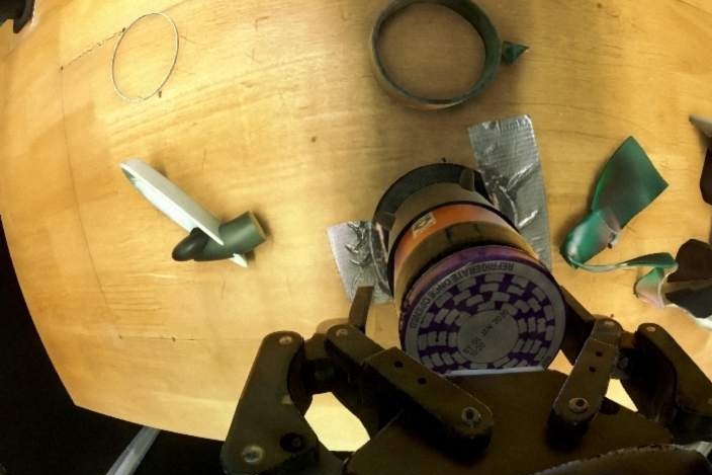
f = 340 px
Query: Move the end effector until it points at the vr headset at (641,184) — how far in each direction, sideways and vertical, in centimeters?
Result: 16.8 cm to the right, then 5.6 cm up.
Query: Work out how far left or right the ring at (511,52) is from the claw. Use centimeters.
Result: 4.5 cm to the right.
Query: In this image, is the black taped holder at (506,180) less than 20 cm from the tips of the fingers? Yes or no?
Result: Yes.
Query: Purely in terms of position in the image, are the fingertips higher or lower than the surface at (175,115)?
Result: Lower.
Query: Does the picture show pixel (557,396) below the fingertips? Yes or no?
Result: Yes.
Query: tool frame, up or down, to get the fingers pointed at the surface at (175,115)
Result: Up.
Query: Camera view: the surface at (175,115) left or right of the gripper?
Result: Left.
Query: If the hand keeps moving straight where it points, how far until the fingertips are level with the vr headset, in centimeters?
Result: 7.8 cm.
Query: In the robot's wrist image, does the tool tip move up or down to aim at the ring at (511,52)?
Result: Up.
